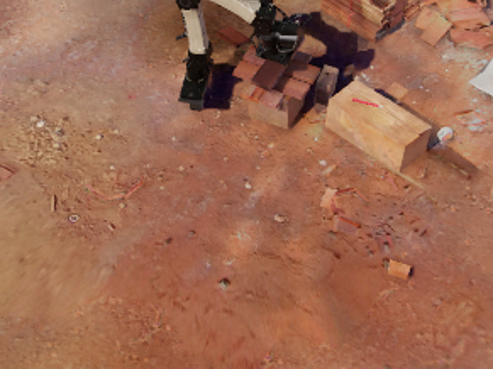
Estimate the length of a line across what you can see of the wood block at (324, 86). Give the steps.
Actual size ≈ 12.9 cm
Endpoints: (320, 102), (331, 67)
Size in the image = √((331 − 320)² + (102 − 67)²) = 37 px
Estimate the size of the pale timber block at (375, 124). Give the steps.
Actual size ≈ 34.2 cm
Endpoints: (332, 97), (422, 153)
Size in the image = √((422 − 332)² + (153 − 97)²) = 106 px
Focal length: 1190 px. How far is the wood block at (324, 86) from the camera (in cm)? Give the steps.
Depth = focal length × actual size ÷ size in the image = 1190 × 12.9 ÷ 37 = 414.9 cm
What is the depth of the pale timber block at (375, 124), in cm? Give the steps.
Depth = focal length × actual size ÷ size in the image = 1190 × 34.2 ÷ 106 = 383.9 cm
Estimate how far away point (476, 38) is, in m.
4.256
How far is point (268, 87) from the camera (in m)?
3.830
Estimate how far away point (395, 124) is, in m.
3.844
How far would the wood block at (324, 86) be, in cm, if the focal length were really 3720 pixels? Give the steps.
Depth = focal length × actual size ÷ size in the image = 3720 × 12.9 ÷ 37 = 1297.0 cm
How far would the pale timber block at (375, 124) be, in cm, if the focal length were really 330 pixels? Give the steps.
Depth = focal length × actual size ÷ size in the image = 330 × 34.2 ÷ 106 = 106.5 cm
